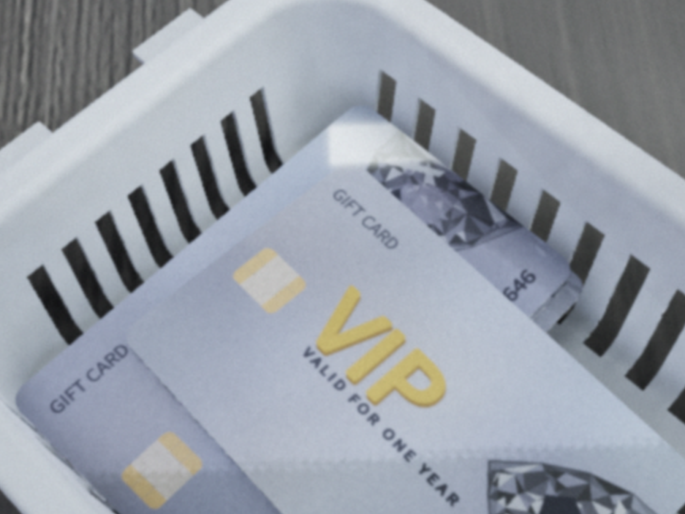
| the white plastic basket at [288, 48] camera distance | 224 millimetres |
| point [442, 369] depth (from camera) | 206 millimetres |
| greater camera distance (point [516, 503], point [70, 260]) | Point [70, 260] |
